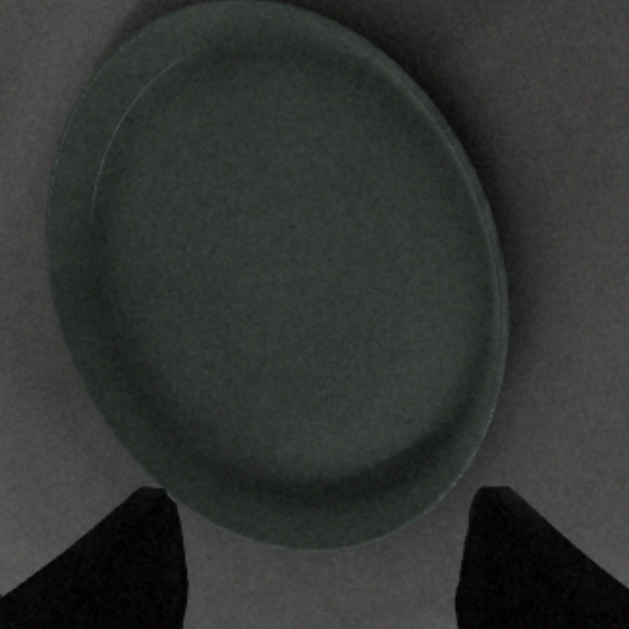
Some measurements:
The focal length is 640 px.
> What's the depth to the spot at <363, 2>, in cm?
17 cm
> Does the spot at <242, 151> sit beyond the 40 cm mark from the camera?
No
> Would you say the spot at <8, 282> is behind the spot at <282, 37>, depth-wise, from the camera's view?
Yes
